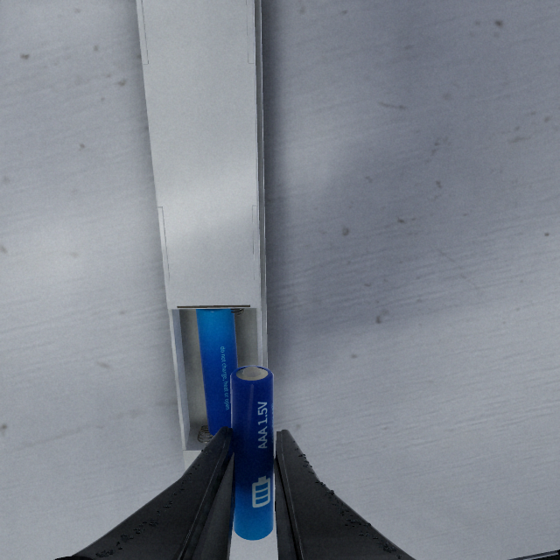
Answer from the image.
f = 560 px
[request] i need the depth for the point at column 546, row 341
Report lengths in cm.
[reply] 17.6 cm
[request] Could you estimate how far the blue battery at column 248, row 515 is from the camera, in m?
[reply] 0.138 m
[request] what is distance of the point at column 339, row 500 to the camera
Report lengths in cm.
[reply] 8.9 cm
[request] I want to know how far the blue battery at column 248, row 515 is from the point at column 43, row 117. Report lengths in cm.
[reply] 11.3 cm
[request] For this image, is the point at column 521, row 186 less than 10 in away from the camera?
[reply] Yes
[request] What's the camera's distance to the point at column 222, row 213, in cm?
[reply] 13.5 cm
